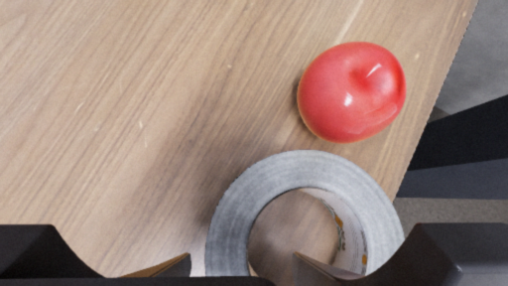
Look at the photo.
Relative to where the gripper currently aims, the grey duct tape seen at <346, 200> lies 7.1 centimetres to the right and 1.4 centimetres up.
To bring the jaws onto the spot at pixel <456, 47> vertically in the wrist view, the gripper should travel 9.3 centimetres up.
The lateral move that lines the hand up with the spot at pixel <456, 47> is 22.0 centimetres to the right.
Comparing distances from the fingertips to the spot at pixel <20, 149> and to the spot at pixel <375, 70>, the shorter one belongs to the spot at pixel <375, 70>.
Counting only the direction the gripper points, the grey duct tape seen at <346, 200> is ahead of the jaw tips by 3.3 centimetres.
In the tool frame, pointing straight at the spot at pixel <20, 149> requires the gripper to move up.
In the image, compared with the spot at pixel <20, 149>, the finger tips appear lower.
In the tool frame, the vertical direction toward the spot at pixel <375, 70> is up.
